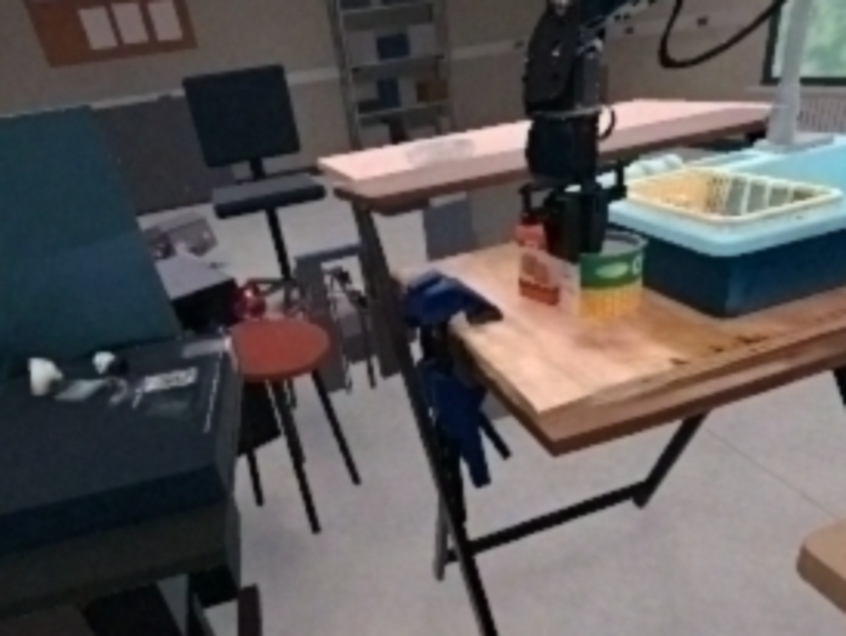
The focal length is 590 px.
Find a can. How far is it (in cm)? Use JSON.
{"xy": [597, 294], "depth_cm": 47.3}
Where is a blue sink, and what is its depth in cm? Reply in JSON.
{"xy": [705, 267], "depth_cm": 49.5}
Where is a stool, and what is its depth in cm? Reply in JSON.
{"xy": [279, 353], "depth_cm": 130.7}
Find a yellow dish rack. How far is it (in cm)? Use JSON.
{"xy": [677, 192], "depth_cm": 61.6}
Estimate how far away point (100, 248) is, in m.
0.679
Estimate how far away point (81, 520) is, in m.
0.508
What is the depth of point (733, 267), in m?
0.479
